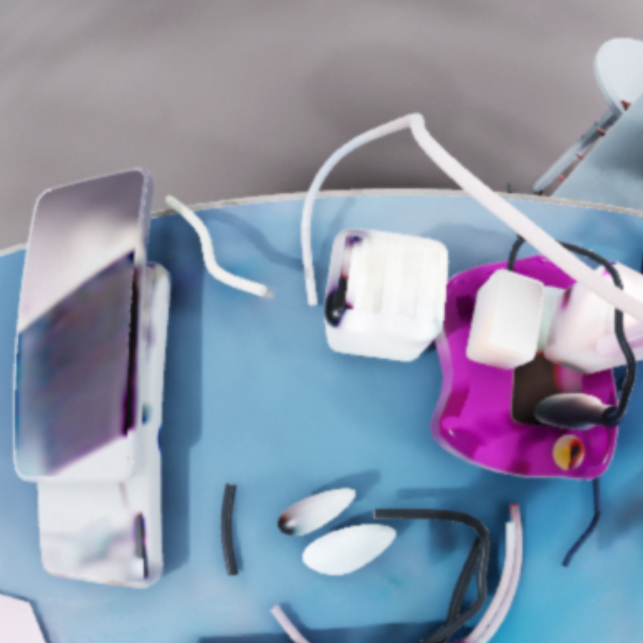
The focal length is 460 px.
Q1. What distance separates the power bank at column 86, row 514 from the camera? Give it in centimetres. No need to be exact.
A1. roughly 19 cm

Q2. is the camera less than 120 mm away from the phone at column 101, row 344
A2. nope

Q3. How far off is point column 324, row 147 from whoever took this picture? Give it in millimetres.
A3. roughly 1106 mm

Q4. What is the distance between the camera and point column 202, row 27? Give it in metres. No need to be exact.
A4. roughly 1.26 m

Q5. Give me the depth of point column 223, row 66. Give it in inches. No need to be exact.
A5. roughly 47 in

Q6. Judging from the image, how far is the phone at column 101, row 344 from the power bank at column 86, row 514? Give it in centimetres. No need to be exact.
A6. roughly 8 cm

